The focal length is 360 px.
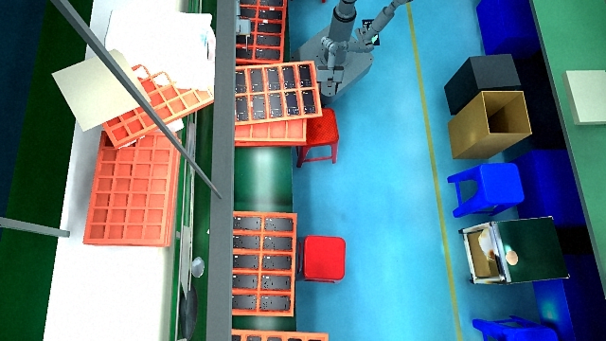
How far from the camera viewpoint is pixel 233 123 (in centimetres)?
108.0

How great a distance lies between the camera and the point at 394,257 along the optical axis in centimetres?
284.7

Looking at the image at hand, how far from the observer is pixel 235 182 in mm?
2175

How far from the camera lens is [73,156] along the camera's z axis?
1.736m

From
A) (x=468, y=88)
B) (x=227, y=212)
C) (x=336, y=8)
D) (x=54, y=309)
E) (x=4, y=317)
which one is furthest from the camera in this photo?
(x=468, y=88)

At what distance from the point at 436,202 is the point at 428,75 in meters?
1.188

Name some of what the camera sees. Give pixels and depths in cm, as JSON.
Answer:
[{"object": "red stool", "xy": [328, 250], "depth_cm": 239.7}]

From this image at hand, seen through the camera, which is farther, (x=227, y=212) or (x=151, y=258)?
(x=151, y=258)

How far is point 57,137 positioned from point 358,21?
8.798ft

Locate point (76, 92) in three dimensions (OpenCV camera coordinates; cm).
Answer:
(-101.0, -34.8, 160.7)

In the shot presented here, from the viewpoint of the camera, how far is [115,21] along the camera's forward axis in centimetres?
174.5

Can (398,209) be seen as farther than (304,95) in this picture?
Yes

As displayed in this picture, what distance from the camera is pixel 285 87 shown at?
89.89 inches

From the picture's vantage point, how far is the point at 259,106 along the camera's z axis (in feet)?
7.344

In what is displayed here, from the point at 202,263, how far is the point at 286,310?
534mm

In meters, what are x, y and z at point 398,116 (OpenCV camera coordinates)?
(0.841, -0.473, 3.190)

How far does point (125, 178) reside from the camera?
158.5 cm

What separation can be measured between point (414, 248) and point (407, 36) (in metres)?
1.980
